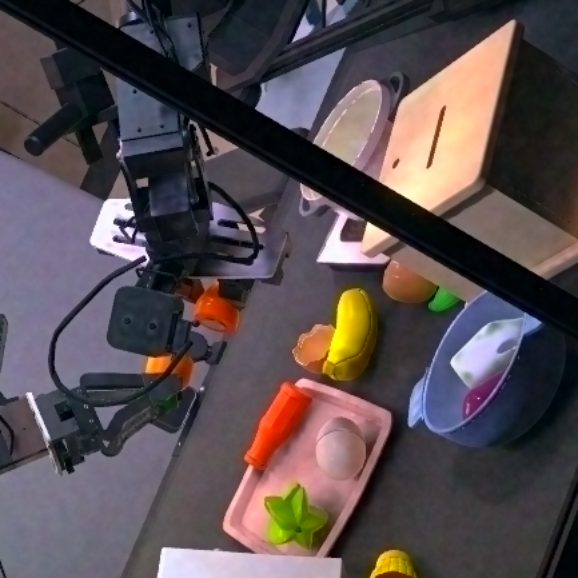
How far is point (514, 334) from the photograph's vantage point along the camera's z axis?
5.101 ft

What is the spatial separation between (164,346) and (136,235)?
11.4 cm

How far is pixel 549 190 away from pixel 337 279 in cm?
41.2

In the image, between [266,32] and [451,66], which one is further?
[266,32]

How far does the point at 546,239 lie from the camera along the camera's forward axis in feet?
5.21

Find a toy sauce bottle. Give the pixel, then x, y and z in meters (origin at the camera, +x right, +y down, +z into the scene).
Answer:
(272, 426), at (-0.014, 0.117, 1.859)

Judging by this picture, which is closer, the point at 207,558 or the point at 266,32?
the point at 207,558

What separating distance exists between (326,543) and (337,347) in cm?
18.2

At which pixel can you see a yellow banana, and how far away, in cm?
[347,353], 179.0 cm

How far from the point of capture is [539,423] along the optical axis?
60.11 inches

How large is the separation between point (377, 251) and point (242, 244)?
0.11 metres

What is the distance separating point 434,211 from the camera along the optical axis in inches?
62.11

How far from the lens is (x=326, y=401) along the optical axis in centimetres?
184.5

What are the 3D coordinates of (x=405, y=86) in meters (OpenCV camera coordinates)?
(0.096, -0.168, 1.821)

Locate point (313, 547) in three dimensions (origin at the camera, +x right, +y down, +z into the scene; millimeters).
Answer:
(19, 205, 1734)

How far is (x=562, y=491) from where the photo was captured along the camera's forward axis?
4.782 feet

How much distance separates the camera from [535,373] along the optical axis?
1491mm

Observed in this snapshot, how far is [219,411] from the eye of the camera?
204.9 centimetres

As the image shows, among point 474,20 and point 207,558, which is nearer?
point 207,558
